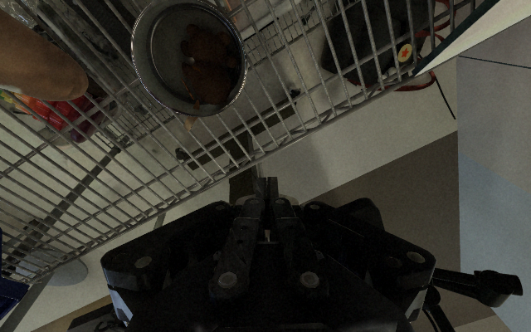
**In camera terms, does the TCP go up or down to point at the white board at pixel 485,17?
[A] down [B] up**
B

**Tell me how much farther the gripper must advance to line up with the white board.
[A] 37 mm [B] 23 mm**
B

**From this vantage point, how far off is the spot at pixel 78,71?
[A] 372 mm [B] 189 mm**
B

**left or right to line up w/ the white board?
[A] left [B] right**
B

**How far ahead of your fingertips is the toy bread, counting only the way the gripper faces?
[A] 41 mm [B] 22 mm**
B

**In which lateral direction, left or right, does the toy bread sit relative to the gripper?
[A] left [B] right**
A

